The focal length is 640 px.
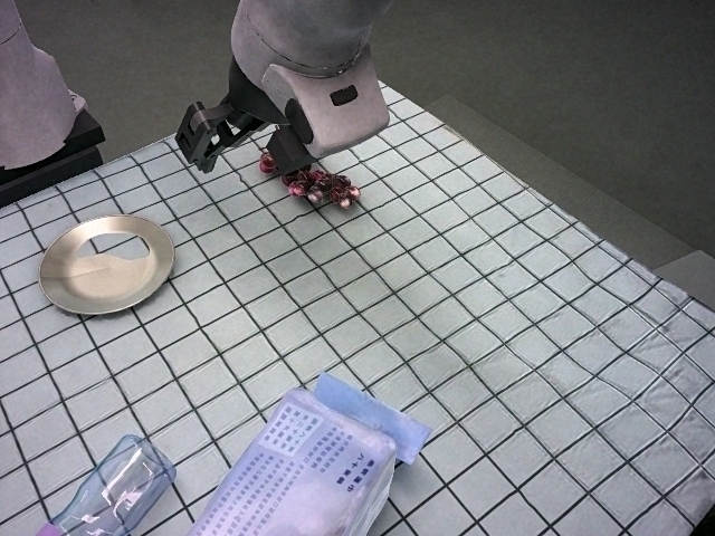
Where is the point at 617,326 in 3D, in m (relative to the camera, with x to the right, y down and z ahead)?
(0.267, 0.060, 0.653)

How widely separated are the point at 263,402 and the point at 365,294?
16.1cm

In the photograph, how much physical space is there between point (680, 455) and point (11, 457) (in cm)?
58.5

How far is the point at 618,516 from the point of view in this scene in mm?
529

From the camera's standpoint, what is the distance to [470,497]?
536mm

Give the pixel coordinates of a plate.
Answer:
(73,279)

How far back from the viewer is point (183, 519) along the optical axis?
51.7 cm

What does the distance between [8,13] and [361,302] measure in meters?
0.481

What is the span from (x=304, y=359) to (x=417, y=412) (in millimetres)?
120

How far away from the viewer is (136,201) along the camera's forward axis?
0.746m

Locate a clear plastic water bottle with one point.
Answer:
(112, 497)

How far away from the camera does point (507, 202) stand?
2.519 ft

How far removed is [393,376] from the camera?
1.985 feet

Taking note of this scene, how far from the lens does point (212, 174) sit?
0.782m

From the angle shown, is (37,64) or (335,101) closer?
(335,101)

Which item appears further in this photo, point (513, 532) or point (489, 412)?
point (489, 412)

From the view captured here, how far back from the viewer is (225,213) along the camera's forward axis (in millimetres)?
740

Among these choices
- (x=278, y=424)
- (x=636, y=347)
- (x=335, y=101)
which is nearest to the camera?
(x=335, y=101)

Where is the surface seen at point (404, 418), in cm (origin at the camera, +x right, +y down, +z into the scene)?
(3.8, 11.9, 50.5)
